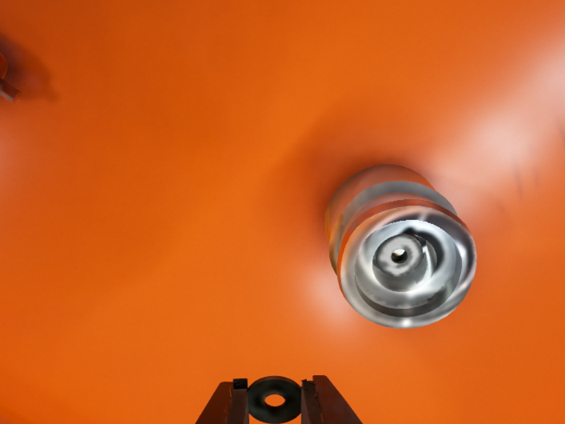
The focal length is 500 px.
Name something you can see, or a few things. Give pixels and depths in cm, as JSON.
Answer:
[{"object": "dark washer", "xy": [284, 387], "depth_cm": 9.2}, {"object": "silver reel spool", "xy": [401, 194], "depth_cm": 11.8}]

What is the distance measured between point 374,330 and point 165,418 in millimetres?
80

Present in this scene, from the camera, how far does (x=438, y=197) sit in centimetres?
12.1

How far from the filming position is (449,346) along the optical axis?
160 mm

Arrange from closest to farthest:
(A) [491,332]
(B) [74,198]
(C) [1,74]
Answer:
(C) [1,74] → (B) [74,198] → (A) [491,332]

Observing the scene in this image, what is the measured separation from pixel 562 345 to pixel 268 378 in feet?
0.377

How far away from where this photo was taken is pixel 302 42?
0.396 feet

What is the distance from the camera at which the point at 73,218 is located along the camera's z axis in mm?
139

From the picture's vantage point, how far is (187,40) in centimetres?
12.0

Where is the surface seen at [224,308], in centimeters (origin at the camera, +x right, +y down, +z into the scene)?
(-1.8, 3.0, 15.2)

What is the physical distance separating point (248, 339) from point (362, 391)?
0.044 m

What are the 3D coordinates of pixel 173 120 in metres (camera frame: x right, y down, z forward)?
(-0.028, -0.023, 0.128)

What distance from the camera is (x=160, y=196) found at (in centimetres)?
13.7

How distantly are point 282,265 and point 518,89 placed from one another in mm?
77

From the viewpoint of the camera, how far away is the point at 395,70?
0.124m

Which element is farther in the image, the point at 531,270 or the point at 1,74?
the point at 531,270

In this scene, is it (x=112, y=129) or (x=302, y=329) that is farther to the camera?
(x=302, y=329)

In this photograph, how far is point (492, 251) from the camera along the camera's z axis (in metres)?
0.146
